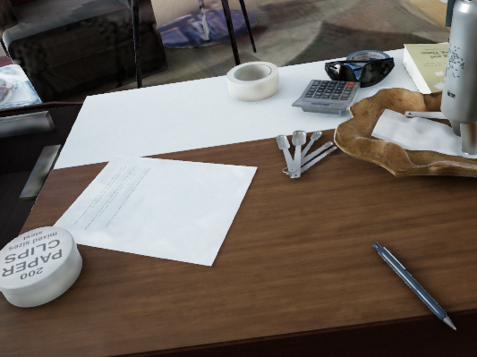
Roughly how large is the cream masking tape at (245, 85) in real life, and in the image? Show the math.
Physical size ~ 10.8 cm
Edges: (228, 85), (279, 77)
Size in pixels = sqrt((279 - 228)**2 + (85 - 77)**2) = 52 px
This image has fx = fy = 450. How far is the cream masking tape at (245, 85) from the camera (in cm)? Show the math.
Depth = focal length * physical size / size in pixels = 450 * 10.8 / 52 = 93.5 cm
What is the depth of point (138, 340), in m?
0.516
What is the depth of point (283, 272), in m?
0.567
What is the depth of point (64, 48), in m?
1.846
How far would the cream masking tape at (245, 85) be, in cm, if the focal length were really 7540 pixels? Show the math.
Depth = focal length * physical size / size in pixels = 7540 * 10.8 / 52 = 1566.0 cm
